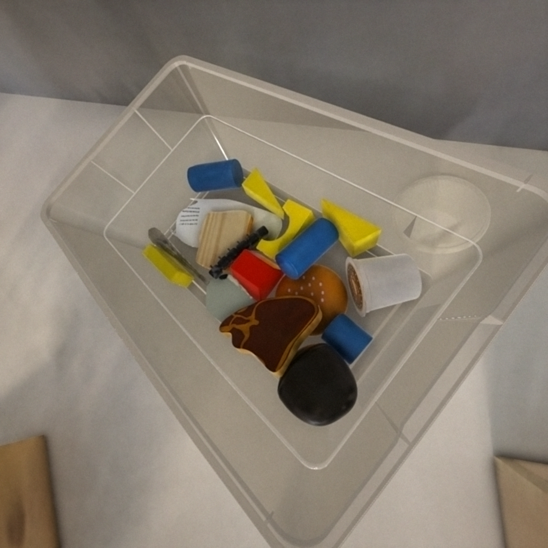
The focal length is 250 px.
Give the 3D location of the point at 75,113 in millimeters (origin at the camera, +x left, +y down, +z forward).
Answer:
(388, -313, 492)

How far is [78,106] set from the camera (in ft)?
1.630

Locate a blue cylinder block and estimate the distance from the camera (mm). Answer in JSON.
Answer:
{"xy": [296, 261], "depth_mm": 212}

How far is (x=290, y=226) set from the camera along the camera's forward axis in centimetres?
23.8

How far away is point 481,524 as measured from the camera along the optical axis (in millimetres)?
168

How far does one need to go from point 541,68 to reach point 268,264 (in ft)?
0.794

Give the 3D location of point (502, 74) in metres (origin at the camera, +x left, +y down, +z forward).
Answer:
(-0.171, -0.149, 0.188)

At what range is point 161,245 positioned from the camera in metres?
0.293

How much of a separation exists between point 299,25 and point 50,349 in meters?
0.456

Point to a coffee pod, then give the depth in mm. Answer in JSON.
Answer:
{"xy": [389, 280], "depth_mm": 185}

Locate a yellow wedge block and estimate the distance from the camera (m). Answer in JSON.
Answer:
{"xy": [352, 232], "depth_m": 0.208}

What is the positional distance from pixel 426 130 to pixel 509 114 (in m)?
0.063

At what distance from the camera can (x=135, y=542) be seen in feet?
0.748

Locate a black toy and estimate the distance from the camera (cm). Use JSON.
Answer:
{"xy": [316, 372], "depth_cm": 17.2}

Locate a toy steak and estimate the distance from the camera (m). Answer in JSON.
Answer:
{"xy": [281, 335], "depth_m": 0.196}

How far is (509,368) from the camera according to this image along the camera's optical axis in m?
0.188

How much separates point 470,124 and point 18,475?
0.553m

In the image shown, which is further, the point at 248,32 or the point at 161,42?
the point at 161,42

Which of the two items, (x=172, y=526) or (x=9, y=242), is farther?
(x=9, y=242)

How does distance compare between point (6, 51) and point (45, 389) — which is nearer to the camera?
point (45, 389)

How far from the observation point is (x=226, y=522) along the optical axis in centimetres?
21.2

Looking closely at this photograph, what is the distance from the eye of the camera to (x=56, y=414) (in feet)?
0.965
